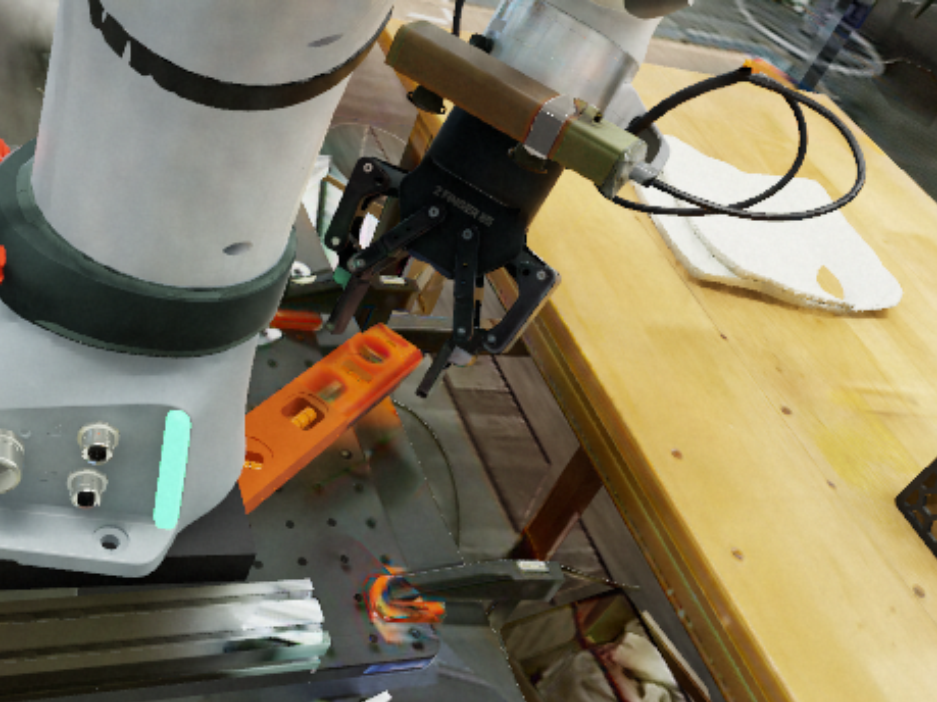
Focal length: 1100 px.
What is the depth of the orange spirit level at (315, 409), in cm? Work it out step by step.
Actual size ≈ 4.4 cm
Edges: (292, 381), (338, 437)
Size in pixels = sqrt((338 - 292)^2 + (437 - 381)^2) = 72 px
Distance = focal length * actual size / size in pixels = 1100 * 4.4 / 72 = 67.2 cm
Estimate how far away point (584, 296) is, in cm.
81.9
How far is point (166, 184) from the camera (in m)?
0.399
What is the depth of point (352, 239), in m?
0.677
